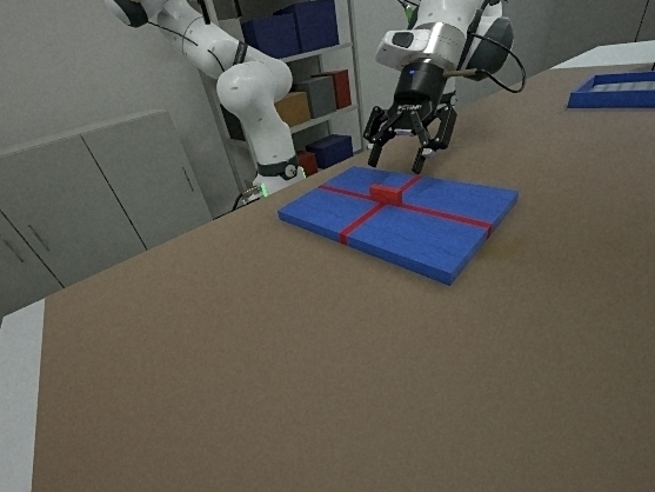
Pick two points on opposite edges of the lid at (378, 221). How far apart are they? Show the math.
True span: about 33.8 cm
Endpoints: (282, 207), (487, 238)
Span in the image = sqrt((487 - 282)^2 + (238 - 207)^2) = 207 px
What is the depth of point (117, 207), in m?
1.49
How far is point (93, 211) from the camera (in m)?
1.44
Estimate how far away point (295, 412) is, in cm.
26.6
